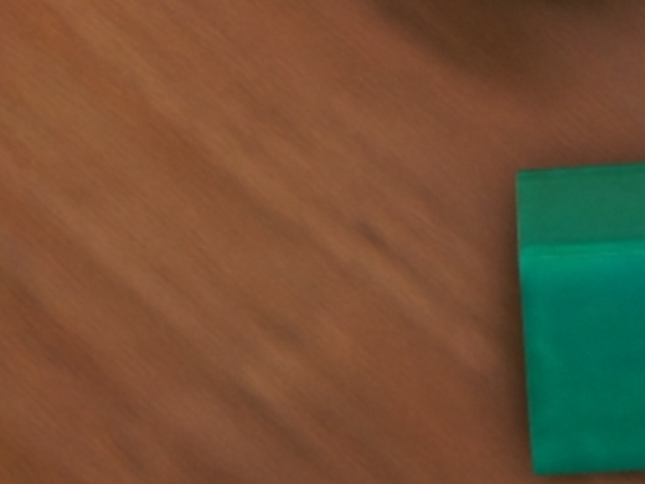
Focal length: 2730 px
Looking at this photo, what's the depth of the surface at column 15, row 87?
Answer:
Maybe 35.4 cm.
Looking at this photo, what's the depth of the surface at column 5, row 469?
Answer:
Maybe 33.4 cm.
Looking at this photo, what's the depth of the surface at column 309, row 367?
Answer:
Maybe 33.5 cm.
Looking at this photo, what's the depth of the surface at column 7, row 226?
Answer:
Maybe 34.7 cm.
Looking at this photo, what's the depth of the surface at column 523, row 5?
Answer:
Maybe 35.2 cm.
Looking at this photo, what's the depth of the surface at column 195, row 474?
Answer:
Maybe 33.1 cm.
